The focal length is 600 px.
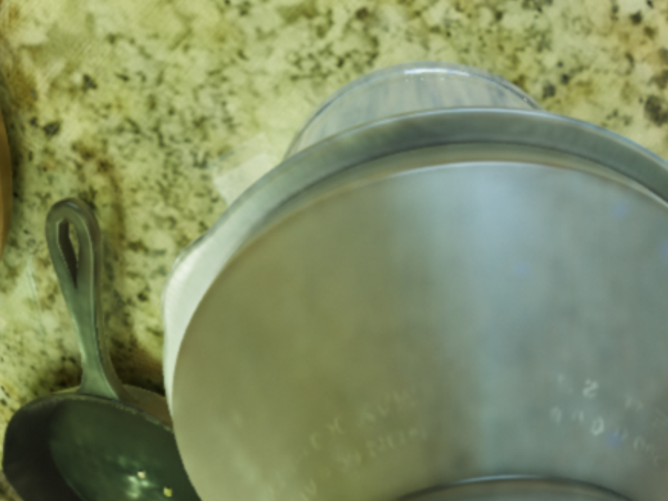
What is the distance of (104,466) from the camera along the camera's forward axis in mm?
338

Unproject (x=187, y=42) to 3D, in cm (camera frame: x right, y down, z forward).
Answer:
(-6.4, -8.6, 23.9)

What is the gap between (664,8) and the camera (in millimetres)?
208

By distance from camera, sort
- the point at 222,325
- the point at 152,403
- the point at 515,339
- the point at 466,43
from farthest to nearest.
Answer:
the point at 152,403, the point at 466,43, the point at 222,325, the point at 515,339

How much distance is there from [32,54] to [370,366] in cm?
24.4

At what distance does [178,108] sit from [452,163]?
0.612ft

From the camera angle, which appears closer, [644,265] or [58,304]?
[644,265]

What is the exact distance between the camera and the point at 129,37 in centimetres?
24.1

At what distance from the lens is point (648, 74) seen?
0.721 ft

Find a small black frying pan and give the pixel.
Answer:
(120,497)

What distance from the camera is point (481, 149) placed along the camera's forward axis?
98 millimetres

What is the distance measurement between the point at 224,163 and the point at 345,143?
0.528 ft

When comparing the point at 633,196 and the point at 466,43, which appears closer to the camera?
the point at 633,196

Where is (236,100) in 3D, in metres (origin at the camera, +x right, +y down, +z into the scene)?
(-0.042, -0.062, 0.246)

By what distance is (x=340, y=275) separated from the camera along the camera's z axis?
3.62 inches

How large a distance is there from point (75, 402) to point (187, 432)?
242mm

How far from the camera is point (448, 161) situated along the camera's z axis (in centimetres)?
9.3

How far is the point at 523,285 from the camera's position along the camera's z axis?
84 mm
